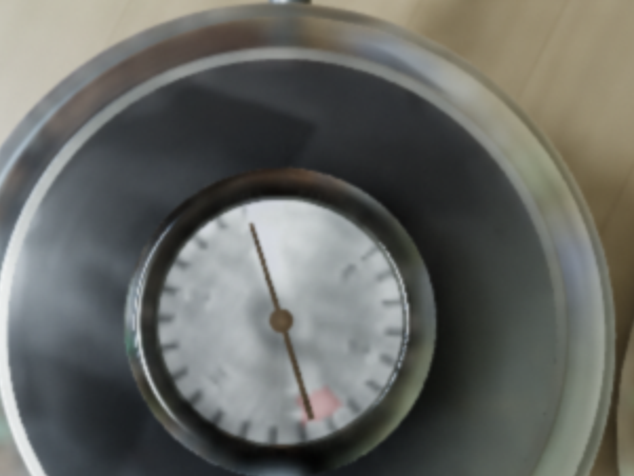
- Which object lies further away from the lens, the surface at (x=335, y=17) or the surface at (x=531, y=72)?
- The surface at (x=531, y=72)
- Compare the depth of the surface at (x=496, y=49) and the surface at (x=523, y=177). Which is farther?
- The surface at (x=496, y=49)
- Distance of the surface at (x=144, y=55) from the lens? [centimetres]
- Around 13 cm
- Could you estimate how far the surface at (x=112, y=232) is from the camera? [centimetres]
- Around 12 cm
- Distance of the surface at (x=85, y=152) from the lens? [centimetres]
- Around 12 cm
